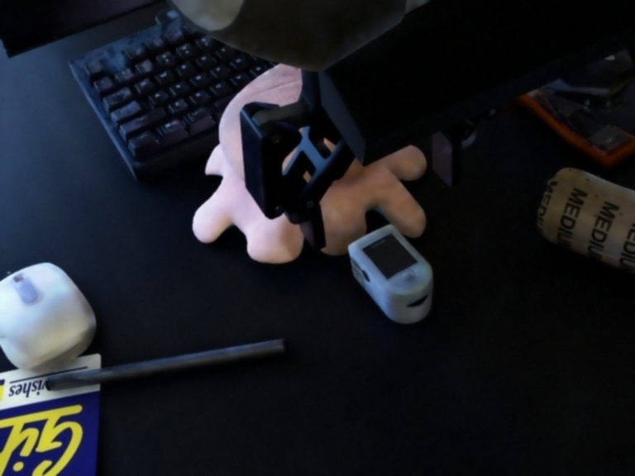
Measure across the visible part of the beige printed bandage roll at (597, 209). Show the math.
True size: about 5.0 cm
Endpoints: (581, 253), (609, 181)
Apparent size = sqrt((609 - 581)^2 + (253 - 181)^2) = 77 px
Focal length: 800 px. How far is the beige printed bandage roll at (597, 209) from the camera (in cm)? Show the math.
Distance from the camera = focal length * true size / apparent size = 800 * 5.0 / 77 = 51.9 cm
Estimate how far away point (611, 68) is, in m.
0.55
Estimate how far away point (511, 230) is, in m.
0.57
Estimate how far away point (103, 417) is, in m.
0.51
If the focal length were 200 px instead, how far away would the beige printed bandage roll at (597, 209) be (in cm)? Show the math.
Distance from the camera = focal length * true size / apparent size = 200 * 5.0 / 77 = 13.0 cm
